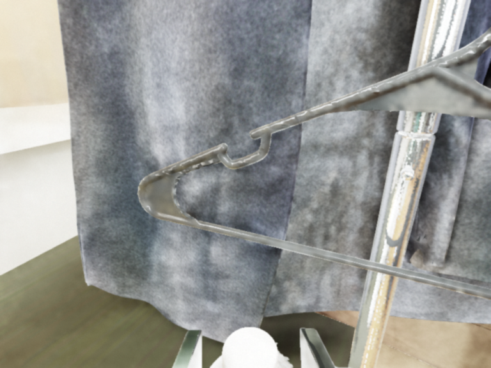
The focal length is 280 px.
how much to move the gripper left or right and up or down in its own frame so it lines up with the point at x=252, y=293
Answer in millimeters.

Right 3 mm; down 21 mm

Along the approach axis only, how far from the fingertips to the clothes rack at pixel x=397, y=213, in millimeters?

57 mm

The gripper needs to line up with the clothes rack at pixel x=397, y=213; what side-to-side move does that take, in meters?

Right 0.105 m

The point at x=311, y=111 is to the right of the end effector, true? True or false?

True

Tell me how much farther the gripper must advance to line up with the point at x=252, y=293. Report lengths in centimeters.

13.3 cm

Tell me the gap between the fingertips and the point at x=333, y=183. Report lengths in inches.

8.4 in

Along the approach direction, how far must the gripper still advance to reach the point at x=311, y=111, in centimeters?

2.9 cm

